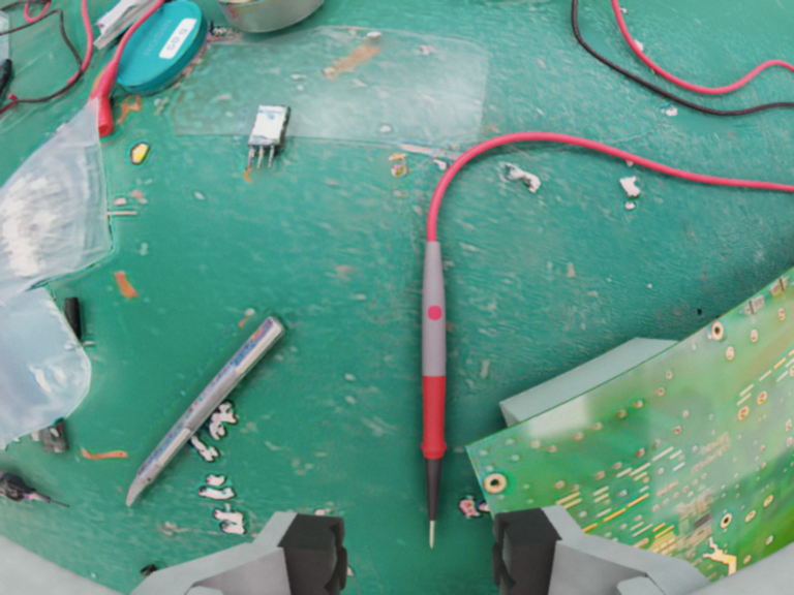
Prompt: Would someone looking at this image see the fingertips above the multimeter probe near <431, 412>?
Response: No.

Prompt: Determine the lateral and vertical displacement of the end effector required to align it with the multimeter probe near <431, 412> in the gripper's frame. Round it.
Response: Right 0.01 meters, then up 0.01 meters.

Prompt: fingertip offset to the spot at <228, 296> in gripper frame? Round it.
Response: Left 0.08 meters, then up 0.06 meters, then forward 0.09 meters.

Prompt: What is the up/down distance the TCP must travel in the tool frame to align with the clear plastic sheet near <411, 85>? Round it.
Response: Up 0.16 meters.

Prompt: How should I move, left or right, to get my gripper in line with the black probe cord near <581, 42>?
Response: Right.

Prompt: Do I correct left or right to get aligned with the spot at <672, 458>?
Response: Right.

